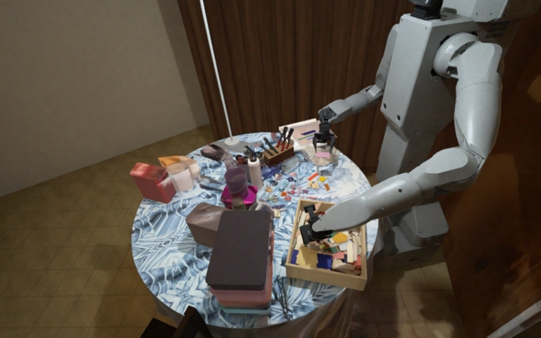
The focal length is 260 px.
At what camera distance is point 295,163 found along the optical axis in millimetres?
1474

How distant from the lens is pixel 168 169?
4.410ft

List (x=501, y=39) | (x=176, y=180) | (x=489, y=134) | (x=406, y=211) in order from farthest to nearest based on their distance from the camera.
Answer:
(x=406, y=211), (x=176, y=180), (x=501, y=39), (x=489, y=134)

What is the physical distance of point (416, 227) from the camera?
5.169 ft

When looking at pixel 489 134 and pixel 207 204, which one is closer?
pixel 489 134

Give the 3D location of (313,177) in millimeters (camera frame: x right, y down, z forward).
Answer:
(237, 44, 1403)

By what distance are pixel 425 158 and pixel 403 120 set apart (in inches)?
12.65

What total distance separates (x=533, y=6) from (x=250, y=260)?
127.8 cm

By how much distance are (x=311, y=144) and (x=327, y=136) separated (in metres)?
0.260

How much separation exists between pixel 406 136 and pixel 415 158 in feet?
0.599

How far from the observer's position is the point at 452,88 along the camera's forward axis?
1.075 meters

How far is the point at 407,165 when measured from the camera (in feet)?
4.372

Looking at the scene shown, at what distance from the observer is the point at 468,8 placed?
35.53 inches

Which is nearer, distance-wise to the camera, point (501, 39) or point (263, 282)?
point (263, 282)

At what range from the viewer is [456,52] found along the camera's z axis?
0.912m

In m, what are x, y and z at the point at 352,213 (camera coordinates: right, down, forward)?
(0.249, 0.133, 0.776)

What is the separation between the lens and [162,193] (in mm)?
1295
